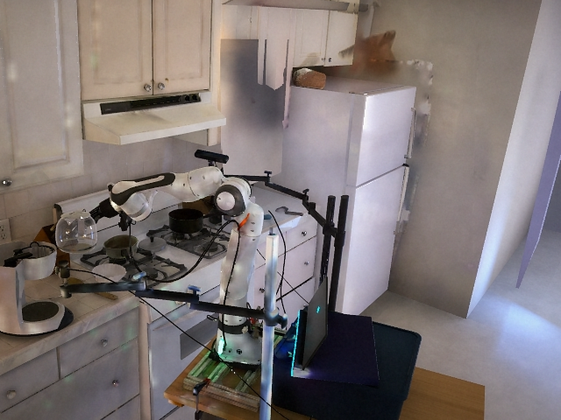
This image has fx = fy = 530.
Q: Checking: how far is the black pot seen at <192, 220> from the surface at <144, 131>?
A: I'd say 2.3 feet.
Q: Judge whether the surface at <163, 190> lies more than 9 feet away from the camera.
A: No
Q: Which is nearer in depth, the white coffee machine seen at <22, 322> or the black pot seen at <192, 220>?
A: The white coffee machine is nearer.
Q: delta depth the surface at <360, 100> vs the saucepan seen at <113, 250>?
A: I'd say 2.0 feet.
